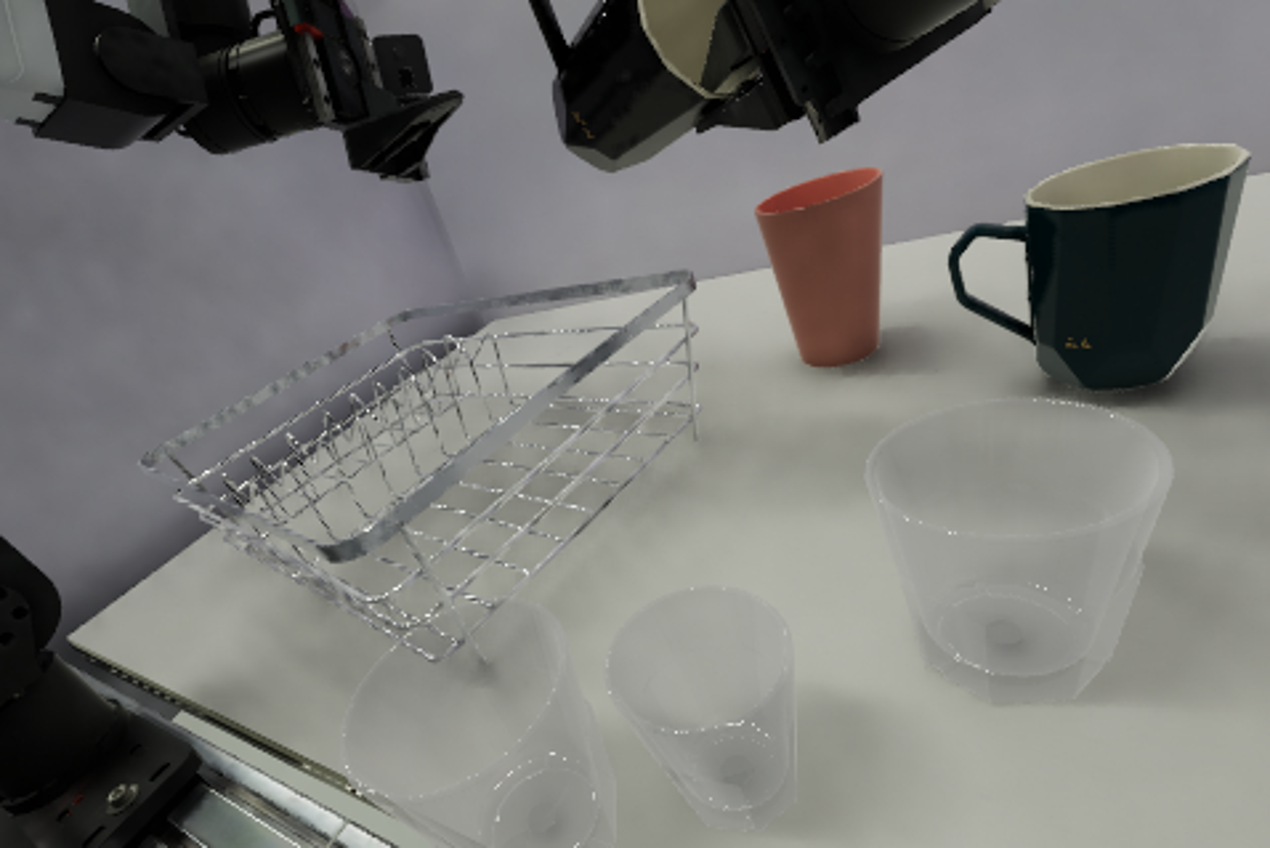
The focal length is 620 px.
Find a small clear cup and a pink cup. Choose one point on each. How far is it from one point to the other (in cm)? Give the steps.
Small clear cup: at (718, 735), depth ≈ 18.5 cm
Pink cup: at (832, 320), depth ≈ 46.9 cm
Offset in the image plane ≈ 24.9 cm
Depth offset = 46.9 - 18.5 = 28.4 cm
Straight-line distance = √(offset in the image plane² + depth offset²) = √(24.9² + 28.4²) = 37.8 cm
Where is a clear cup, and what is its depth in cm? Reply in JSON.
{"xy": [516, 785], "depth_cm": 18.8}
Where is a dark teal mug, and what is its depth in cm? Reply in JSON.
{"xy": [1157, 243], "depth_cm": 29.6}
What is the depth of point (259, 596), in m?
0.513
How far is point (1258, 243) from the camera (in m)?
0.431
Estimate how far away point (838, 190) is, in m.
0.481
